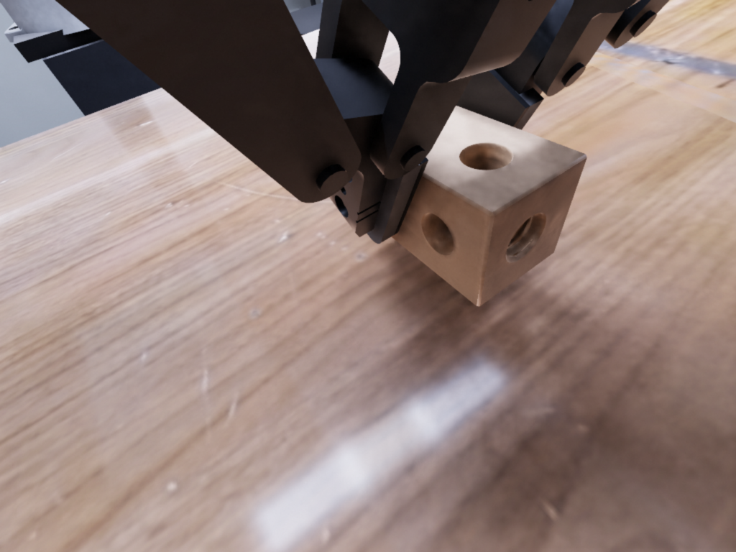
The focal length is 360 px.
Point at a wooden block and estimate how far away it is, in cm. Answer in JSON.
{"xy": [479, 209], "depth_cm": 7.0}
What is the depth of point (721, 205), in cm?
13.3
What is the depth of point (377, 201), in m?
0.088
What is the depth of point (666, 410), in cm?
9.2
